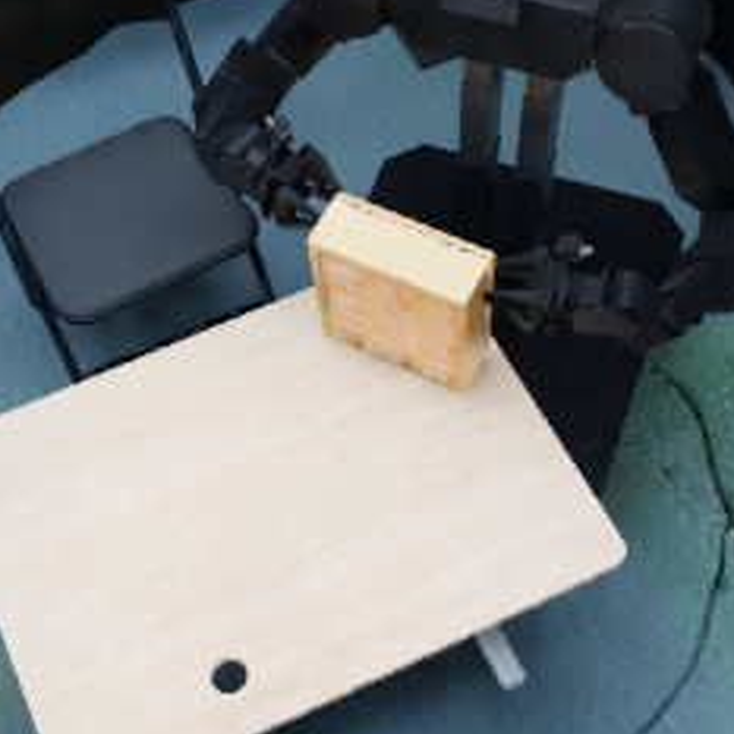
**Question:** Tell me the distance from the viewpoint to the light wooden tea box. Use m.
**Answer:** The range from the camera to the light wooden tea box is 1.6 metres.

**Question:** From this photo, how wide is the light wooden tea box? Use m.
**Answer:** The span of the light wooden tea box from edge to edge is 0.3 metres.

